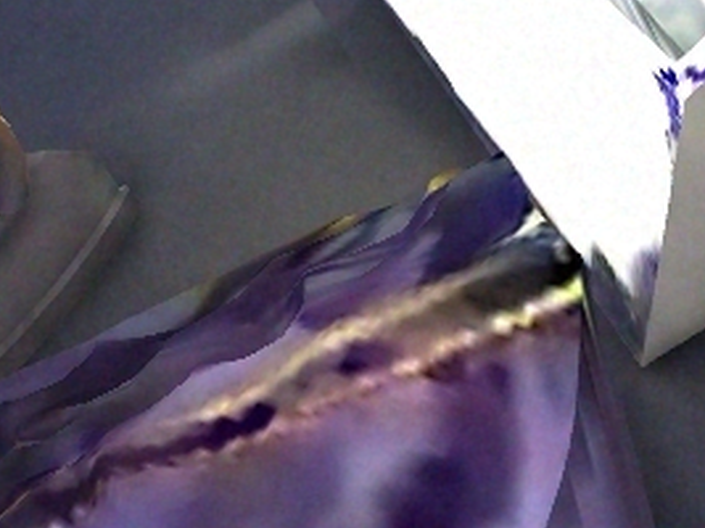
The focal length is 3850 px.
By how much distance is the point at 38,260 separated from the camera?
5.332 feet

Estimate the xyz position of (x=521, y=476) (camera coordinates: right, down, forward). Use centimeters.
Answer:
(5.6, 7.0, 127.3)

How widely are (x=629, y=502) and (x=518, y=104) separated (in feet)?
0.796

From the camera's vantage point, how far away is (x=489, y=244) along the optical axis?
135.3 cm

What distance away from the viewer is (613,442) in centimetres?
133.1

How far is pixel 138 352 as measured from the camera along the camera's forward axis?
1520 millimetres

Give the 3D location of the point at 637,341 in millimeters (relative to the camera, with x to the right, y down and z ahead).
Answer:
(110, 30, 1496)

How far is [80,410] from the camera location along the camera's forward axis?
4.886ft

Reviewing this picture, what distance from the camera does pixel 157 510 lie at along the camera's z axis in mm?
1352

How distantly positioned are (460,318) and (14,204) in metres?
0.342

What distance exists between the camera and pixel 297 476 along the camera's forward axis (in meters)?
1.332

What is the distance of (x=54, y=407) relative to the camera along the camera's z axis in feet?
4.947

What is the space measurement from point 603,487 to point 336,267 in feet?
0.593

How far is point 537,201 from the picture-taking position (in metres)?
1.566

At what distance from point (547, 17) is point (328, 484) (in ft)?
0.718

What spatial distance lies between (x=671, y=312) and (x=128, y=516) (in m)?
0.247

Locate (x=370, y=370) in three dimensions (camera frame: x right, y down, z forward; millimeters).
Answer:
(6, 37, 1343)
